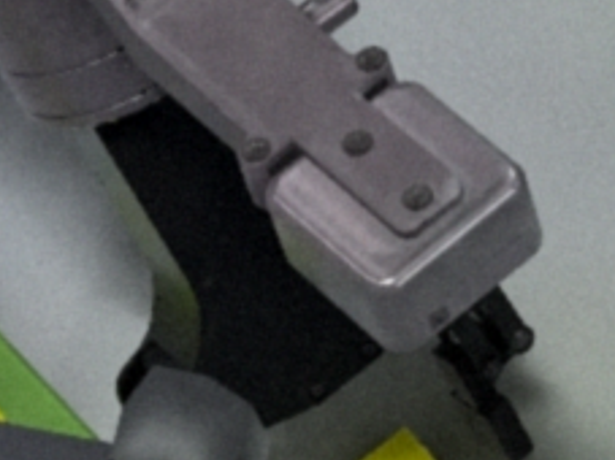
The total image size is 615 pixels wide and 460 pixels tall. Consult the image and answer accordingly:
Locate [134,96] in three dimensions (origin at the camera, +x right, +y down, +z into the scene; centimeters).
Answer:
(-3.8, -3.0, 96.9)

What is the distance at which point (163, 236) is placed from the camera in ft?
3.28

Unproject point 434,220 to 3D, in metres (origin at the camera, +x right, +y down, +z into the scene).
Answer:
(0.025, -0.002, 0.874)

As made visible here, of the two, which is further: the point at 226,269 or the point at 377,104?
the point at 226,269

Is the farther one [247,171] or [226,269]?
[226,269]

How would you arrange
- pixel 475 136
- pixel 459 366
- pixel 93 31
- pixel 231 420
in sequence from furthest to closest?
1. pixel 459 366
2. pixel 93 31
3. pixel 475 136
4. pixel 231 420

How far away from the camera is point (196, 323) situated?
3.322 feet

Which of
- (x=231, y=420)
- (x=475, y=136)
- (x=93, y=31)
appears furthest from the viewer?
(x=93, y=31)

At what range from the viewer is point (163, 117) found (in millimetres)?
989

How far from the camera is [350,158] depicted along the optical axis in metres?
0.89

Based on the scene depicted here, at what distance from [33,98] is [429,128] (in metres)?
0.12

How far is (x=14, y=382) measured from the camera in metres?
1.08

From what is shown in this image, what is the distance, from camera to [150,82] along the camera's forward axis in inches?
38.11

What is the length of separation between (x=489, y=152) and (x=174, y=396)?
1.595ft

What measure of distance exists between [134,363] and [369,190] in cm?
16.7

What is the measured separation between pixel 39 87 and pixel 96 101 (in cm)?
1.4

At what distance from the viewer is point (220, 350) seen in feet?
3.33

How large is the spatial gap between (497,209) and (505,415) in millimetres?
195

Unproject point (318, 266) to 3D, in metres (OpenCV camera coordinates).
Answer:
(0.002, 0.007, 0.888)

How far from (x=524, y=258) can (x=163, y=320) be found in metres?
0.16

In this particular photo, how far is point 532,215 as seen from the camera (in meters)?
0.89

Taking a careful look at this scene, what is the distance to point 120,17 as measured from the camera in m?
0.92

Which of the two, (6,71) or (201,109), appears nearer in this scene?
(201,109)
